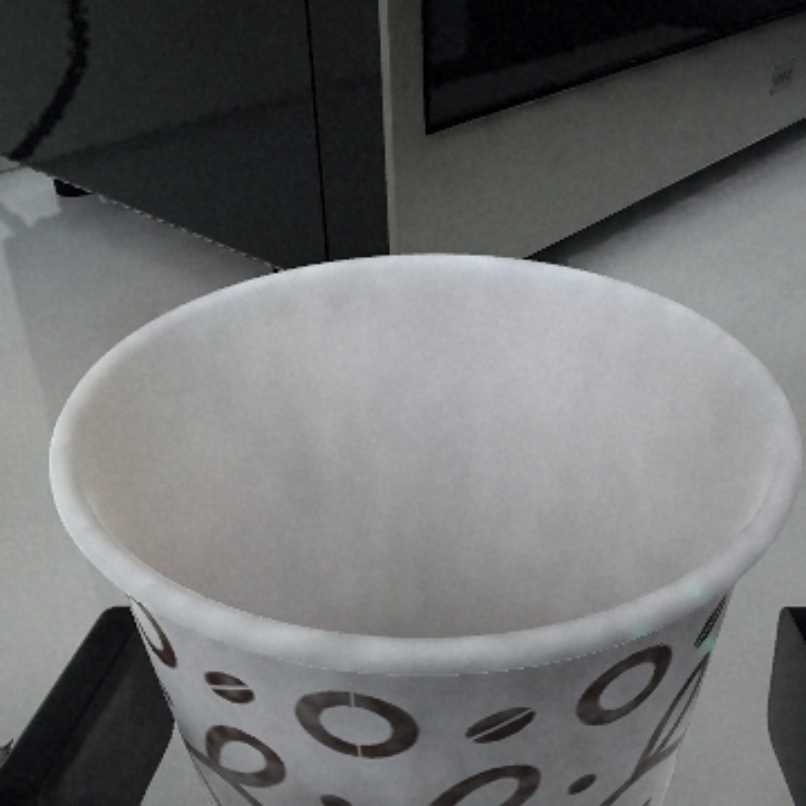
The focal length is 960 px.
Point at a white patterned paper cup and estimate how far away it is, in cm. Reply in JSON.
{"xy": [437, 540], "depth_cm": 17.7}
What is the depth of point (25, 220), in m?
0.486
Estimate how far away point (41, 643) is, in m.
0.237
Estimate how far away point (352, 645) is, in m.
0.083
